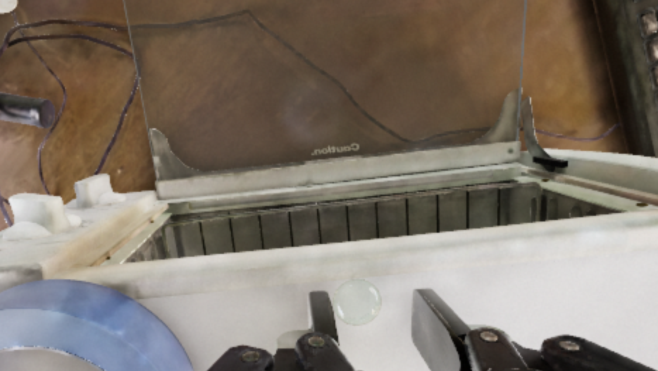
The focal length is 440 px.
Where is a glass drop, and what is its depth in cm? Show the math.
Location: (358, 306)
Edge pixels: (357, 279), (357, 325)
Size in the image = 325 − 279 = 46 px
Real size ≈ 1.8 cm
Distance from the camera = focal length × real size ÷ size in the image = 440 × 1.8 ÷ 46 = 17.2 cm
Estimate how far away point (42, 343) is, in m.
0.153
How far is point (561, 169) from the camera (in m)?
0.289
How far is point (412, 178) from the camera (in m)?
0.330
